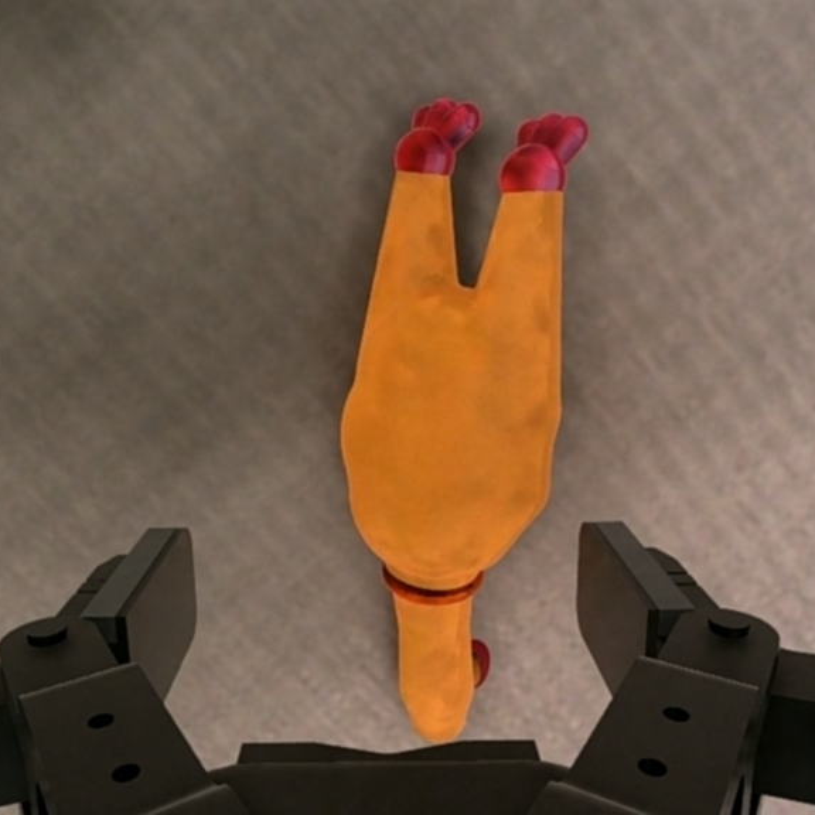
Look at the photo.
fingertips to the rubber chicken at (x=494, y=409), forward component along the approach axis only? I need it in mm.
About 10 mm.

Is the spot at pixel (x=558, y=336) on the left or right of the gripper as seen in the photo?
Right for the spot at pixel (x=558, y=336).

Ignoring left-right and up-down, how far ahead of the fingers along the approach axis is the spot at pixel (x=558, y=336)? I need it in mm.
The spot at pixel (x=558, y=336): 16 mm.

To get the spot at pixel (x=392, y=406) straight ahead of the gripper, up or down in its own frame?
Move up.

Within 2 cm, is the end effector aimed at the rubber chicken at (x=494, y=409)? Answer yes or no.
no

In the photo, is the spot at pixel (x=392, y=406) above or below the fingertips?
In the photo, the spot at pixel (x=392, y=406) is above the fingertips.

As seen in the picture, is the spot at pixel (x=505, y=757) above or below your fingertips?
The spot at pixel (x=505, y=757) appears below the fingertips in the picture.

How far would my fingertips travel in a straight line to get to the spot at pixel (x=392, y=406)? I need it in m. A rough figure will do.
approx 0.03 m

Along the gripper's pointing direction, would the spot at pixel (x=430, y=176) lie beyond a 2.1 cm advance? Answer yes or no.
yes

